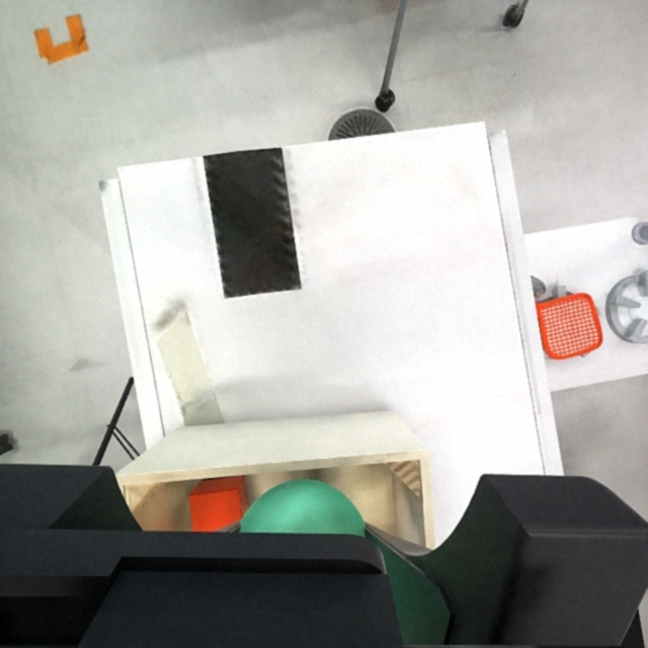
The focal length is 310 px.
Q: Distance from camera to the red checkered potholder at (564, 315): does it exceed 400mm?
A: yes
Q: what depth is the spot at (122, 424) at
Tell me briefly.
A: The spot at (122, 424) has a depth from the camera of 994mm.
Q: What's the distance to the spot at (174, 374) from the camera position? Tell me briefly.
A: The spot at (174, 374) appears at a camera distance of 187mm.
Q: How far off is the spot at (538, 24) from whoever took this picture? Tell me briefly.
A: Measured from the camera, the spot at (538, 24) is 1043mm away.
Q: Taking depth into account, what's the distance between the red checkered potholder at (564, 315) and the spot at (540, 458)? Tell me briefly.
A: Going straight from the red checkered potholder at (564, 315) to the spot at (540, 458) covers 477mm.
